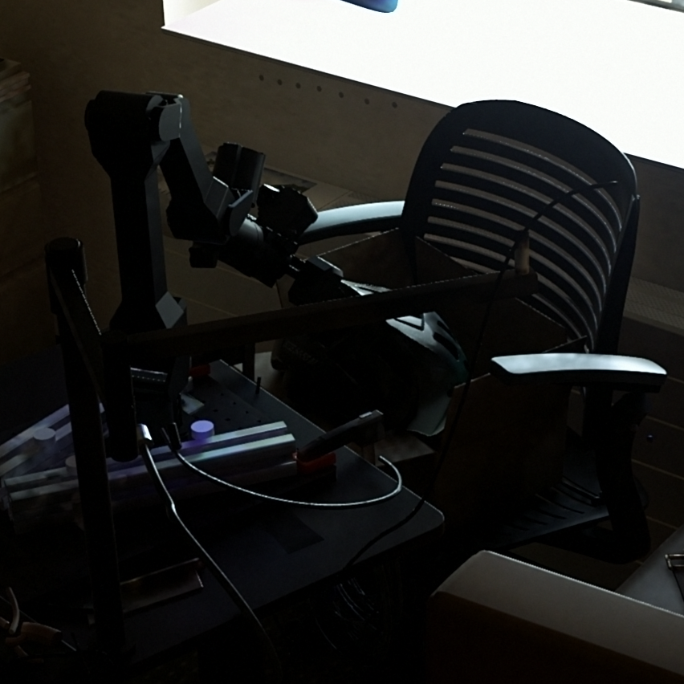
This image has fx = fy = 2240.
Depth estimate for the black office chair near (567, 140), please. Reply in plain English. Answer: Roughly 2.9 meters from the viewpoint.
Work out how far pixel (122, 376) is from the camera's viewpoint. Reply in plain English. Answer: Approximately 1.7 meters.
For this image, determine the depth of pixel (78, 629). Reply in plain English. Answer: 2.2 meters.
Let me know the depth of pixel (165, 531). Reply in plain English. Answer: 2.3 meters or so.
In terms of distance from the camera, does pixel (14, 486) exceed pixel (559, 149)? (yes/no) Answer: no
Between pixel (280, 396) and the grey cable near (383, 461), how far is it? Reply in plain English. Answer: I'd say 0.4 meters.
nearer the camera? the grey cable near (383, 461) or pixel (280, 396)
Reply in plain English. Answer: The grey cable near (383, 461) is nearer the lens.
